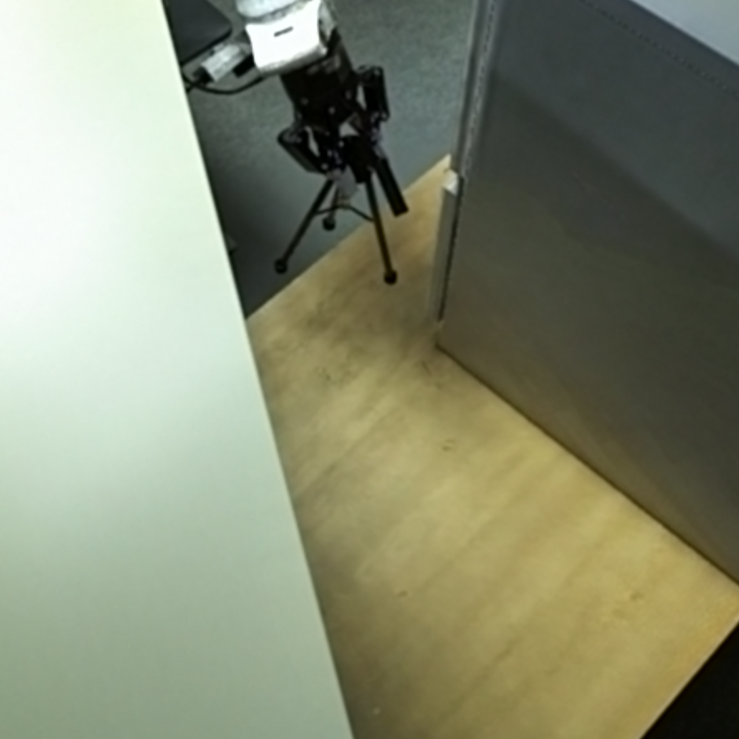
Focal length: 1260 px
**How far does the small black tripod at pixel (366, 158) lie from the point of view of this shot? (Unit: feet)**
about 4.2 feet

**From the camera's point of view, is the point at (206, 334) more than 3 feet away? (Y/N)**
N

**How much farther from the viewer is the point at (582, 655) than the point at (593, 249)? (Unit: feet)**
about 0.7 feet

